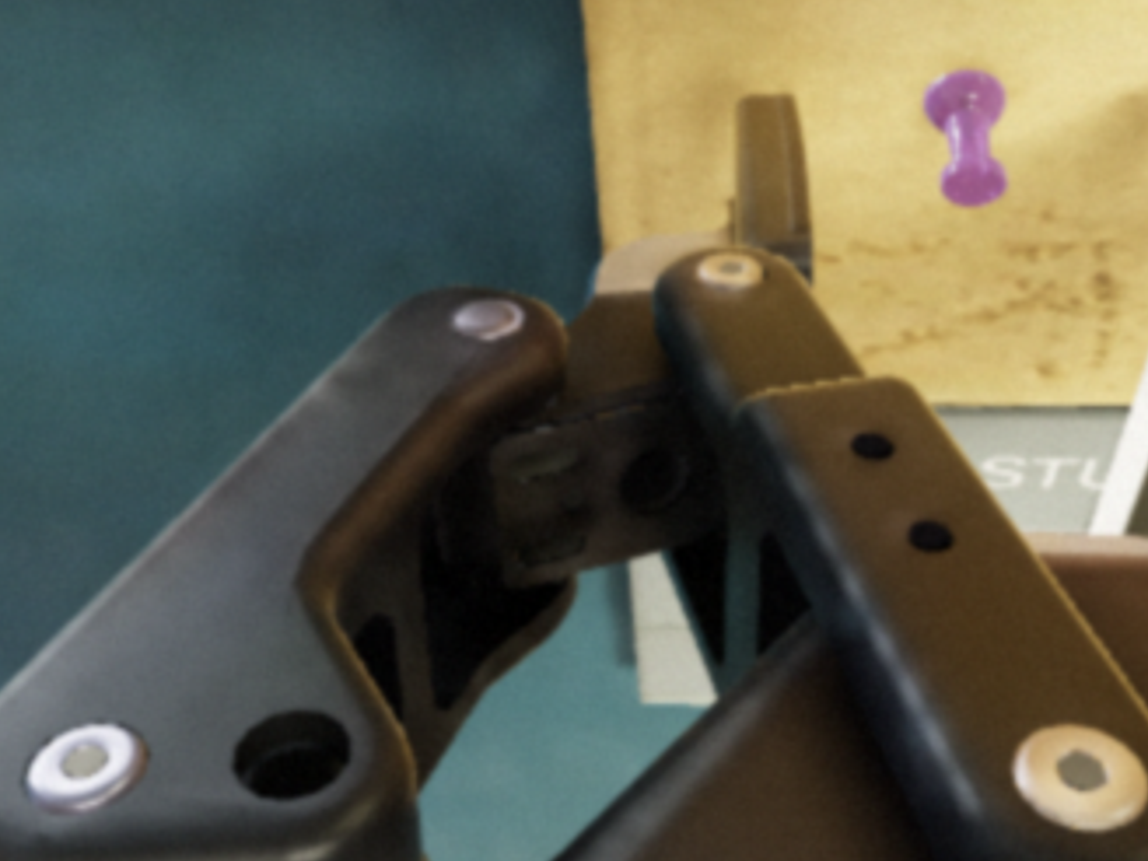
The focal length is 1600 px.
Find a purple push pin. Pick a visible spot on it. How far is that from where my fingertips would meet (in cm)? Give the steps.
Where the fingertips would meet: at (993, 179), depth ≈ 17.0 cm
Purple push pin: at (967, 106), depth ≈ 17.3 cm
Ahead = object depth − fingertip depth = 17.3 − 17.0 = 0.3 cm
Right of the fingertips ≈ -0.2 cm
Down from the fingertips ≈ -0.8 cm
Distance = √(ahead² + right² + down²) = √(0.3² + (-0.2)² + (-0.8)²) = 0.9 cm
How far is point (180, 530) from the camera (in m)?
0.10
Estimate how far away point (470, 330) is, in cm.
11.7
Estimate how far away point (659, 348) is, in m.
0.12
